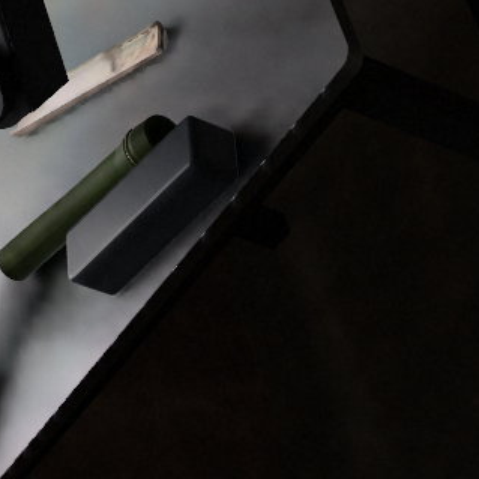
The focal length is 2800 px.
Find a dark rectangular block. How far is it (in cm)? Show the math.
Position in the image: (113, 236)
Endpoints: (73, 282), (229, 130)
Size in the image = sqrt((229 - 73)^2 + (282 - 130)^2) = 218 px
Actual size: about 21.7 cm
Depth = focal length * actual size / size in the image = 2800 * 21.7 / 218 = 278.7 cm
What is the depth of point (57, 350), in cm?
277.4
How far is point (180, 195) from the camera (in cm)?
260.1
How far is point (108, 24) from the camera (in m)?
2.886
